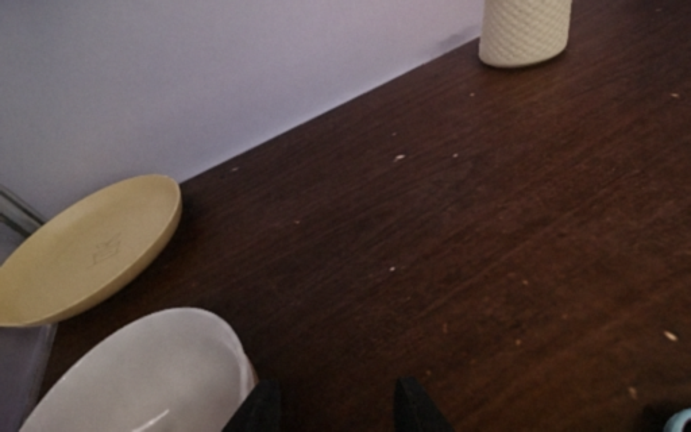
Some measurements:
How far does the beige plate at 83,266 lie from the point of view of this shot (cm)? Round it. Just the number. 34
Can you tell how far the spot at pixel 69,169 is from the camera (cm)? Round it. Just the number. 40
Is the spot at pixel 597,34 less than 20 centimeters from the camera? No
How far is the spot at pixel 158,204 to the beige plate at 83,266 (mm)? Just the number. 98
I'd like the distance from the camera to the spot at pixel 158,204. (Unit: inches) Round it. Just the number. 15
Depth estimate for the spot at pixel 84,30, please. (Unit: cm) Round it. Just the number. 34
